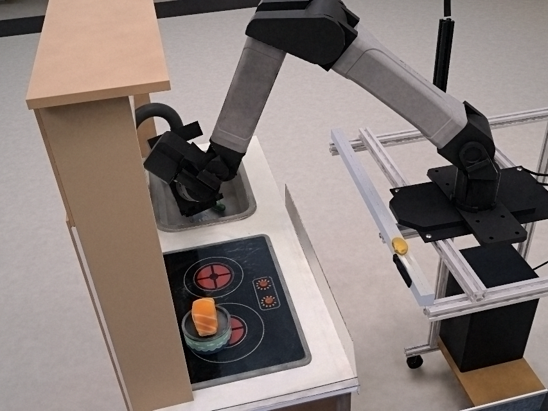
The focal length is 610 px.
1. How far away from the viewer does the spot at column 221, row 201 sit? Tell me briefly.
1.2 m or so.
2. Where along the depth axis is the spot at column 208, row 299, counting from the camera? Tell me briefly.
I'd estimate 0.8 m.
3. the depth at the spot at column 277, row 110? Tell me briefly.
The camera is 2.8 m from the spot at column 277, row 110.
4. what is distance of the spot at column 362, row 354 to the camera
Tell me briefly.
The depth is 1.7 m.
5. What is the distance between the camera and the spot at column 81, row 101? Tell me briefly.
I'd estimate 0.5 m.
